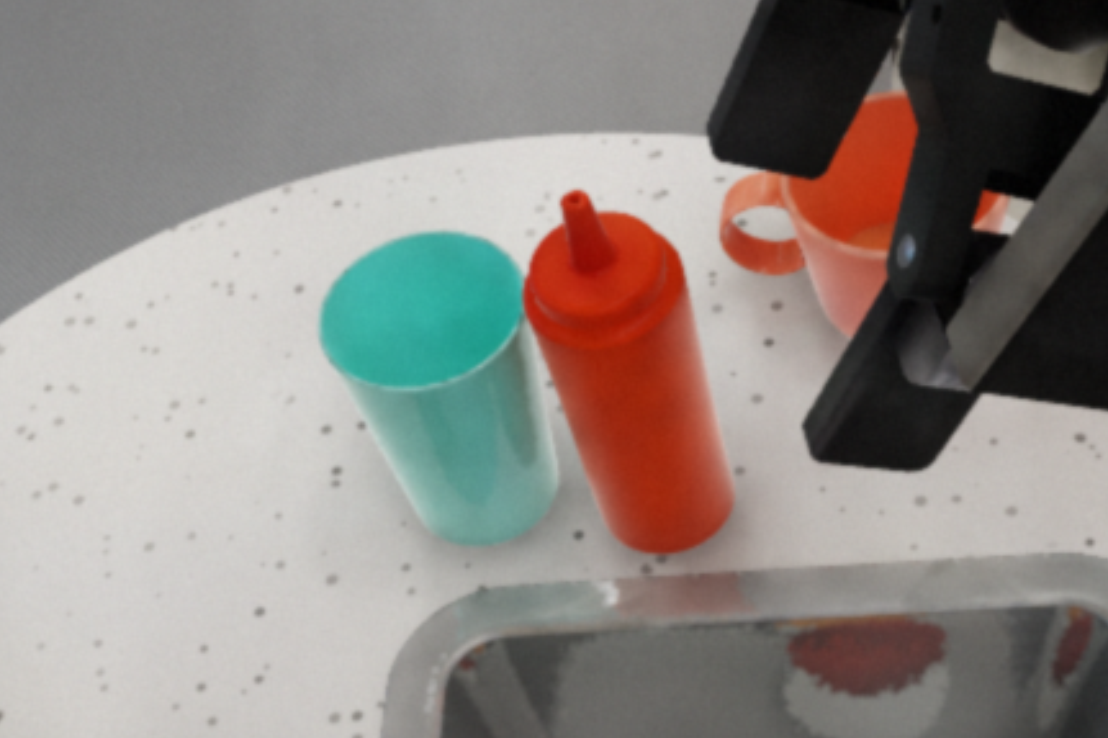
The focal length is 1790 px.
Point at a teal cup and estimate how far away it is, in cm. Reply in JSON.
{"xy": [446, 315], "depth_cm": 43.5}
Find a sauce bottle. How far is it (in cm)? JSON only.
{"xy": [651, 399], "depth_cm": 38.6}
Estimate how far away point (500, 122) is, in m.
0.66
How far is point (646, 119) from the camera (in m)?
0.66
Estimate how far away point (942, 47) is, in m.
0.23
